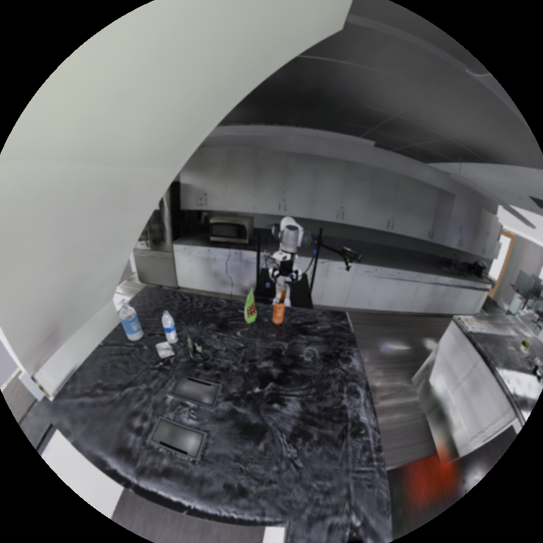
Distance of the large pump bottle seen at (125, 316) from the lens?
Its depth is about 34.9 in.
What's farther from the viewpoint: the small water bottle seen at (170, 324) or pixel (257, 255)?
Pixel (257, 255) lies farther out.
Along the viewing direction, how far away is the table flap lid seen at (207, 392)?
Around 30.4 in.
